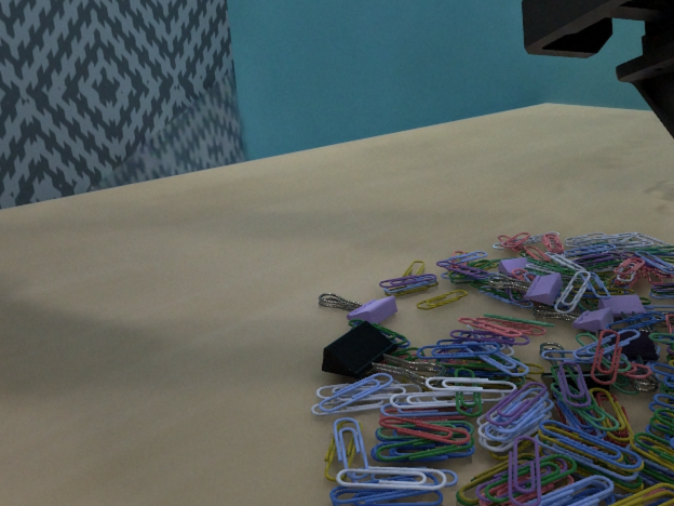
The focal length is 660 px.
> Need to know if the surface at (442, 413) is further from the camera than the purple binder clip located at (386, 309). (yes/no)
No.
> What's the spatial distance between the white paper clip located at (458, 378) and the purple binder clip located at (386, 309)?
7.1 centimetres.
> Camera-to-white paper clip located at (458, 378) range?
20.8 centimetres.
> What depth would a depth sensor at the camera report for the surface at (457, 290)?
29.7 centimetres.
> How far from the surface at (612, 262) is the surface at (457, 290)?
8.1 centimetres.
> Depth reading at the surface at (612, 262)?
31.2 centimetres.
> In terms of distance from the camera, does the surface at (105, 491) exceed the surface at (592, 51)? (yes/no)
No.
